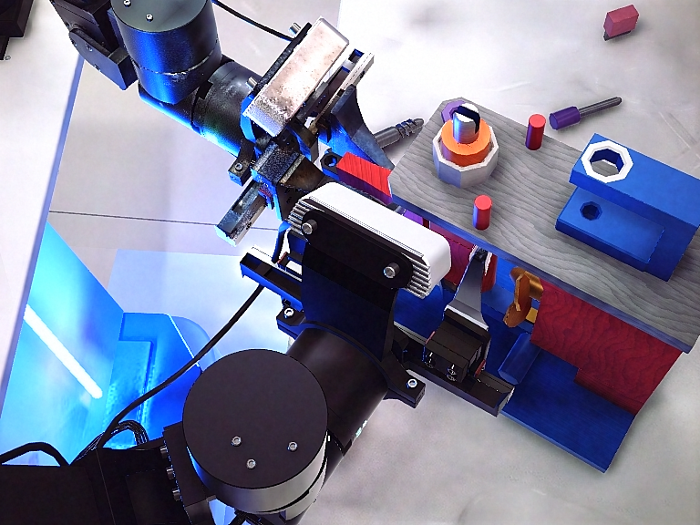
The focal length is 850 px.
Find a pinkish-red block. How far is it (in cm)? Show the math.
Pixel: (614, 18)
Opposite edges: (603, 27), (638, 15)
Size in pixels = √((638 − 603)² + (27 − 15)²) = 37 px
Real size ≈ 3.0 cm
Depth = focal length × real size ÷ size in pixels = 850 × 3.0 ÷ 37 = 68.9 cm
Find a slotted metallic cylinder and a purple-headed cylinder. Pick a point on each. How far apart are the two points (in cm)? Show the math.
Slotted metallic cylinder: pixel (463, 118), depth ≈ 43.4 cm
Purple-headed cylinder: pixel (563, 118), depth ≈ 69.1 cm
Offset in the image plane ≈ 12.4 cm
Depth offset = 69.1 − 43.4 = 25.7 cm
Distance = √(offset in the image plane² + depth offset²) = √(12.4² + 25.7²) = 28.5 cm
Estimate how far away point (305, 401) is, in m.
0.358
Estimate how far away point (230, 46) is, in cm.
173.8
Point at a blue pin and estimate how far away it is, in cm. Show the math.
Pixel: (517, 360)
Opposite edges: (506, 380), (530, 342)
Size in pixels = √((530 − 506)² + (380 − 342)²) = 45 px
Real size ≈ 3.1 cm
Depth = focal length × real size ÷ size in pixels = 850 × 3.1 ÷ 45 = 58.6 cm
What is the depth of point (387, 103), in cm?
73.2
